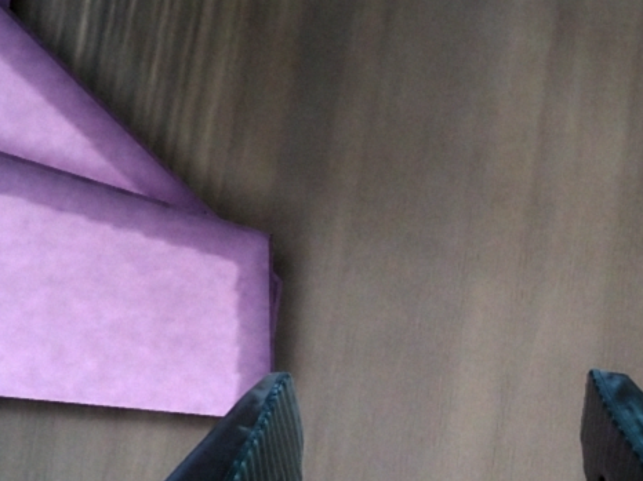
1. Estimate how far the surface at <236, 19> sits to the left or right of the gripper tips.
4.5cm to the left
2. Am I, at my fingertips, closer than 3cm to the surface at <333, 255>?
No
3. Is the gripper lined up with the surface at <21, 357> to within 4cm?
No
